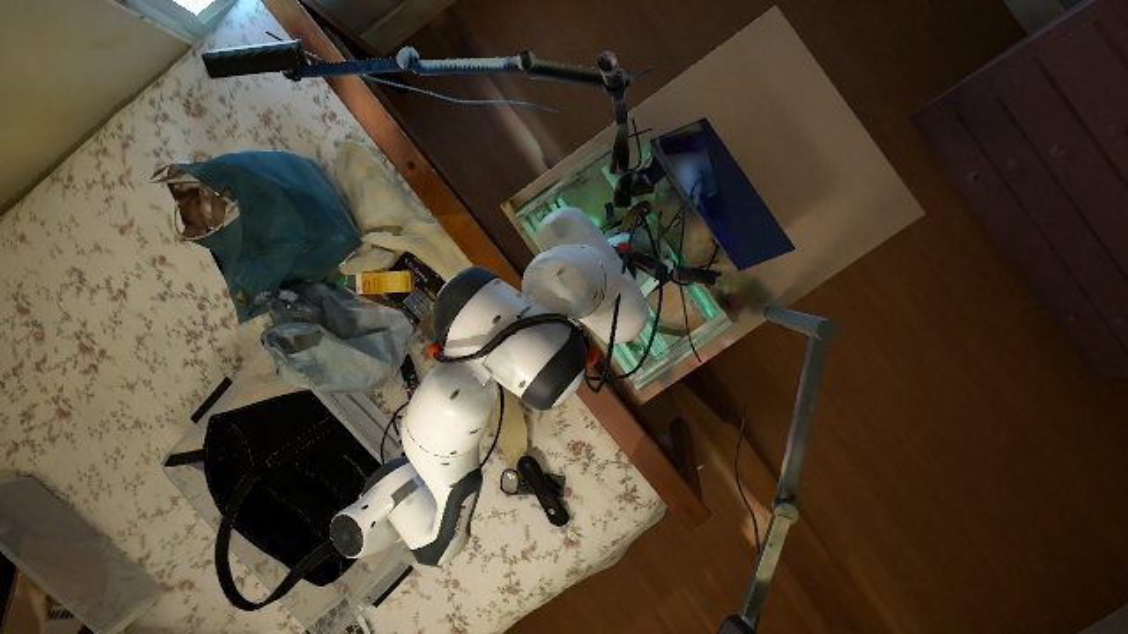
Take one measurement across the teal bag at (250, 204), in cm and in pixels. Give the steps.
Real size: about 34.6 cm
Edges: (218, 156), (304, 285)
Apparent size = sqrt((304 - 218)^2 + (285 - 156)^2) = 155 px
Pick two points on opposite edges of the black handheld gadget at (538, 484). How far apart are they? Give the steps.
Real size: about 19.1 cm
Edges: (521, 456), (563, 524)
Apparent size = sqrt((563 - 521)^2 + (524 - 456)^2) = 80 px
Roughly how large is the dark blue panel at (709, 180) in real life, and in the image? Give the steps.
Real size: about 29.9 cm
Edges: (675, 130), (765, 260)
Apparent size = sqrt((765 - 675)^2 + (260 - 130)^2) = 158 px
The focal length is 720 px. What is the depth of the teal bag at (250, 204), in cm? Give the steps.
Depth = focal length * real size / apparent size = 720 * 34.6 / 155 = 160.7 cm
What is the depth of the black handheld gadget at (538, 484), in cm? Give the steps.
Depth = focal length * real size / apparent size = 720 * 19.1 / 80 = 171.9 cm
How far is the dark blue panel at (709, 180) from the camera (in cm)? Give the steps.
Depth = focal length * real size / apparent size = 720 * 29.9 / 158 = 136.3 cm
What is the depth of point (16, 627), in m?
1.616
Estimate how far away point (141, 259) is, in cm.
178.2
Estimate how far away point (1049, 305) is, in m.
2.242
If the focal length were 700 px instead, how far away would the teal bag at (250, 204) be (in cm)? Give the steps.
Depth = focal length * real size / apparent size = 700 * 34.6 / 155 = 156.3 cm
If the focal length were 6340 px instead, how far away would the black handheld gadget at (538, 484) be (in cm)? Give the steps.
Depth = focal length * real size / apparent size = 6340 * 19.1 / 80 = 1513.7 cm
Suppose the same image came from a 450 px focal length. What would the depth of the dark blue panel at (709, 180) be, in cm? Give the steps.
Depth = focal length * real size / apparent size = 450 * 29.9 / 158 = 85.2 cm
